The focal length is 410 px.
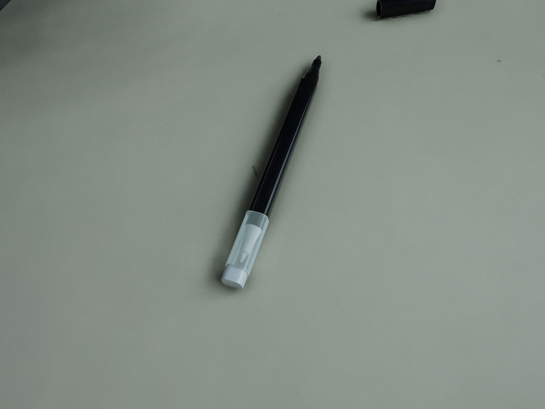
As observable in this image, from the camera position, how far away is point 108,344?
16.9cm

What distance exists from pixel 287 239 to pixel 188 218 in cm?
4.9

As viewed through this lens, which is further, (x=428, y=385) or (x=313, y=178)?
(x=313, y=178)

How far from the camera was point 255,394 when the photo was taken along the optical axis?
15.5 centimetres

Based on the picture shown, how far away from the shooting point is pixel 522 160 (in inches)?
7.62

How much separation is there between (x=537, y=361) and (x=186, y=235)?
15.1cm

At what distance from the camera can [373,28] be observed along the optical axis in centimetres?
24.6

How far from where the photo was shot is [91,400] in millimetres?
160

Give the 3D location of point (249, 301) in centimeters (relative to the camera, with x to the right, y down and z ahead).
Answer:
(-1.0, 4.1, 17.3)

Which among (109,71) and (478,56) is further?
(109,71)

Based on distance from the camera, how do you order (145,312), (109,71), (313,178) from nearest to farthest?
(145,312) < (313,178) < (109,71)

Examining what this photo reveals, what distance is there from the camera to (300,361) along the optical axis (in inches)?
6.28

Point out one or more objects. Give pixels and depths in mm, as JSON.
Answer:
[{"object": "black marker", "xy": [287, 138], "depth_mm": 199}]

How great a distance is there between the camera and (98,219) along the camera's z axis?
0.199 metres

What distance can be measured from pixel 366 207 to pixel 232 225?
0.206 feet

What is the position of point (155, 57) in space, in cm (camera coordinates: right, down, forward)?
(-7.2, -9.0, 25.0)

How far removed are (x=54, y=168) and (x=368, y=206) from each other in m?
0.164

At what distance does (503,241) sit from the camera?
0.176m
